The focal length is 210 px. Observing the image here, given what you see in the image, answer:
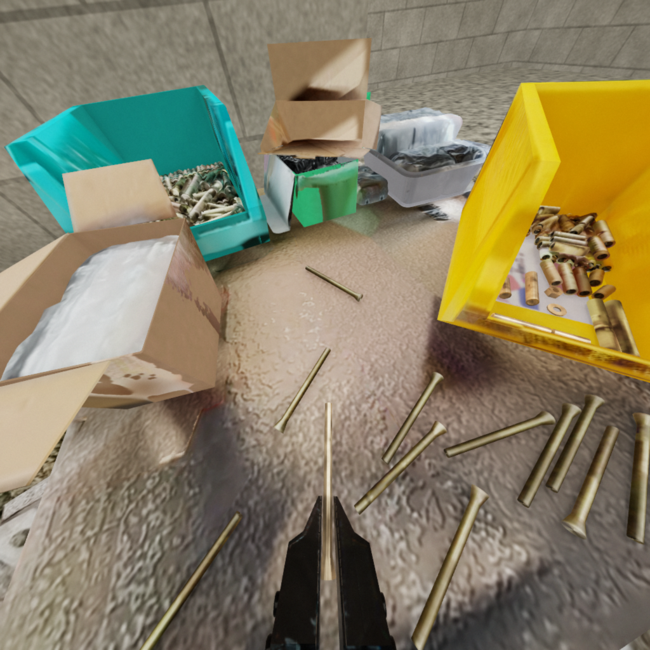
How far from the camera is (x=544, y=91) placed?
183 millimetres

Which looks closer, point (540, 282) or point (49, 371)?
point (49, 371)

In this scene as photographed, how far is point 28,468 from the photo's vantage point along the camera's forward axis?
0.069 metres

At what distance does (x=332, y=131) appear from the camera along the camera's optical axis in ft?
0.973

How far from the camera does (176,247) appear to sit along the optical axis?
13.8 cm

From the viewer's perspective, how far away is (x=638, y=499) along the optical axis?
10.6cm

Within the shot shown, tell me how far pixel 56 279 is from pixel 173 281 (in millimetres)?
85

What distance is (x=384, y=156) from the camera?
289mm

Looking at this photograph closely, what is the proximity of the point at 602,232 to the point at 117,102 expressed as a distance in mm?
567

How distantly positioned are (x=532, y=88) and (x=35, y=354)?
39.2 centimetres

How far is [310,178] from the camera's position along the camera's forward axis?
9.54 inches

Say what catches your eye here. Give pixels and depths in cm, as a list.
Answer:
- box [340, 119]: 28.5 cm
- long brass rod [515, 429]: 12.6 cm
- teal bin [158, 132]: 29.0 cm
- long gold rod [326, 571]: 9.2 cm

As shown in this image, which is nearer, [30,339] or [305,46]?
[30,339]

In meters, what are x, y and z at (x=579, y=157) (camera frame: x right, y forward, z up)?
(0.248, 0.200, 0.163)

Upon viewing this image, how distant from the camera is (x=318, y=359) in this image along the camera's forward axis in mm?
164

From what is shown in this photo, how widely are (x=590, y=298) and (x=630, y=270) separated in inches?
1.28

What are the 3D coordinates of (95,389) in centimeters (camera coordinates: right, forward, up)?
(-12.7, 11.3, -3.6)

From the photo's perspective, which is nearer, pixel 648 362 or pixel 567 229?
pixel 648 362
